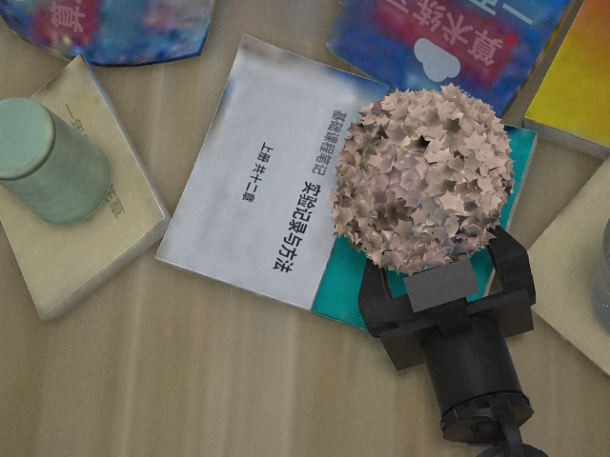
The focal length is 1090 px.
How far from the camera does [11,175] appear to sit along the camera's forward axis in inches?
32.65

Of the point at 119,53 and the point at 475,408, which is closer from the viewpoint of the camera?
the point at 475,408

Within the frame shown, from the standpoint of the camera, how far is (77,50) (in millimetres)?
982

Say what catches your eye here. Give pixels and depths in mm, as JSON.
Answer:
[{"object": "pale green cup", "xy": [51, 159], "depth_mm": 839}, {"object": "potted pink flower plant", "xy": [417, 183], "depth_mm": 689}]

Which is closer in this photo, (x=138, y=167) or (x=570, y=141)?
(x=570, y=141)

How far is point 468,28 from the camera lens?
89.6 cm

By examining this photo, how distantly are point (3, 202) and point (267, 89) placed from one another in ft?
0.822

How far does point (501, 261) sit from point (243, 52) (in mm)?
324

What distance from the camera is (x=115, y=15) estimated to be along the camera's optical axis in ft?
3.239

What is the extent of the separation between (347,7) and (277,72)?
82 mm

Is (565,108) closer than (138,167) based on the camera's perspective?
Yes

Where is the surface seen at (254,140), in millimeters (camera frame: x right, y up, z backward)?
(-42, 74, -919)

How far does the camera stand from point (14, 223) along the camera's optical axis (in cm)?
94.1

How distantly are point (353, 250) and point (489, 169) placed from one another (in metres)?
0.200

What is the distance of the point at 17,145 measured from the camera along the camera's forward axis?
834 millimetres

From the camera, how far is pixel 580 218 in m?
0.847

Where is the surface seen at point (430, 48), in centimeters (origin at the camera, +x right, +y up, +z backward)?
(10.3, 14.9, -89.9)

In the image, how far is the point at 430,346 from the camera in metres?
0.735
